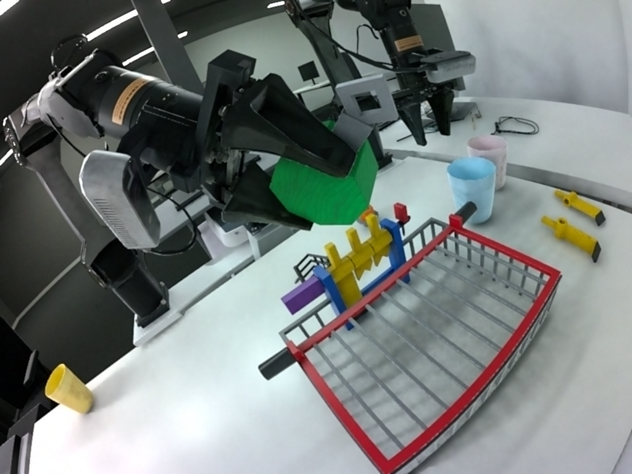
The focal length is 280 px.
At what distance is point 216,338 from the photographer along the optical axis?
0.386 meters

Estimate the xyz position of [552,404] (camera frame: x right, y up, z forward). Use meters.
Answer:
(0.214, -0.152, 0.151)

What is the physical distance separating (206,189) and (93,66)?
151 mm

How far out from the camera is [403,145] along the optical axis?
720mm

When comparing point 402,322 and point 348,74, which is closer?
point 402,322

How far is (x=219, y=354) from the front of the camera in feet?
1.175

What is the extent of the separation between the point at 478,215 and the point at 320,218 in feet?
0.922

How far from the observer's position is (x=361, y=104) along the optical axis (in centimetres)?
55.0

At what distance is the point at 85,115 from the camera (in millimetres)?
140

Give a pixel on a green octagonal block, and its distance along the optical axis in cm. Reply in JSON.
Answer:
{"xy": [347, 193], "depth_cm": 17.3}

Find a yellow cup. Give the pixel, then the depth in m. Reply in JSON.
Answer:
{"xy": [69, 388], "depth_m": 0.296}

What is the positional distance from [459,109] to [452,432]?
38.47 inches

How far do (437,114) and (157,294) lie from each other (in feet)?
1.925

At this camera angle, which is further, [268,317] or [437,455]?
[268,317]

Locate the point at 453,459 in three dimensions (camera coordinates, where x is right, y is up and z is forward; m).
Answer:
(0.117, -0.189, 0.160)

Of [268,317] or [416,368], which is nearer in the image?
[416,368]

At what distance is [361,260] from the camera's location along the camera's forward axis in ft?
0.921

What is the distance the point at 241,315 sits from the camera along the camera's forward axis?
0.410 meters

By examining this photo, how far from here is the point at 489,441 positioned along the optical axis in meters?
0.158
